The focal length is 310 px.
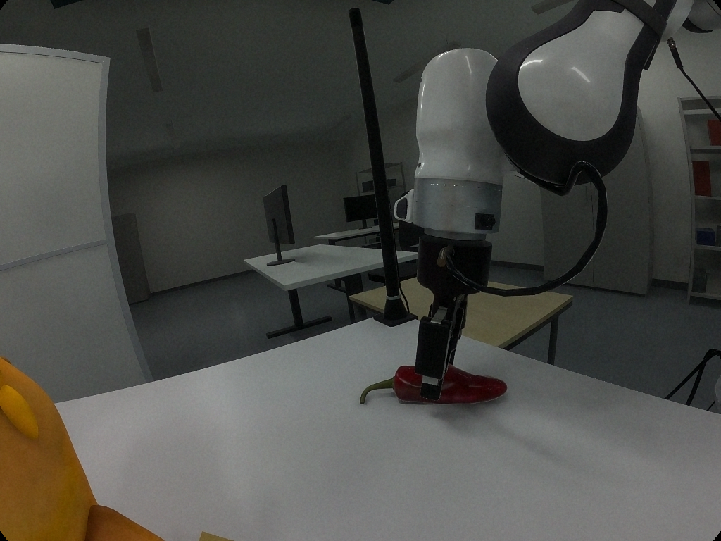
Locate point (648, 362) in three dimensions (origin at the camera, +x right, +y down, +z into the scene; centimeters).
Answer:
(171.3, 54.6, 118.6)

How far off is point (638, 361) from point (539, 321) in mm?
1437

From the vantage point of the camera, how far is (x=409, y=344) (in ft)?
1.672

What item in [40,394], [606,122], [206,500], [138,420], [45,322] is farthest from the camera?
[45,322]

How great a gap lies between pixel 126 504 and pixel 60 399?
0.833 metres

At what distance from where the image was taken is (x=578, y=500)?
0.151 m

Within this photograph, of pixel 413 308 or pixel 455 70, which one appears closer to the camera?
pixel 455 70

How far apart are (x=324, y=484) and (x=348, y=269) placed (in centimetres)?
121.5

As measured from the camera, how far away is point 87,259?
0.740 metres

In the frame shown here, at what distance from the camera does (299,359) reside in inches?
19.89

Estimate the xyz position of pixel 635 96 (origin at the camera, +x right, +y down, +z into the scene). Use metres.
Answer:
(0.166, -0.105, 0.110)

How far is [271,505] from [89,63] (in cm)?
140.9

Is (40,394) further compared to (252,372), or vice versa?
(252,372)

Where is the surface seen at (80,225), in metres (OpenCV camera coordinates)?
(-0.933, -0.151, 0.712)

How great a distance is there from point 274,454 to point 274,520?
89mm

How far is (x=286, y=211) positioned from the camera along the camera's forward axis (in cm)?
170.9

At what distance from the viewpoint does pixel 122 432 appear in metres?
0.294

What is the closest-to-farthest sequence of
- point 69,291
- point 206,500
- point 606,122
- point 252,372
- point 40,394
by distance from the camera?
point 40,394 → point 606,122 → point 206,500 → point 252,372 → point 69,291

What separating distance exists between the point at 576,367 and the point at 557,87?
1856 millimetres

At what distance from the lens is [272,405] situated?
373mm

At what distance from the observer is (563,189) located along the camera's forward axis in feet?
0.499

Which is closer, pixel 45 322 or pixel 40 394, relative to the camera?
pixel 40 394

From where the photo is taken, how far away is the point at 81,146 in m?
0.681
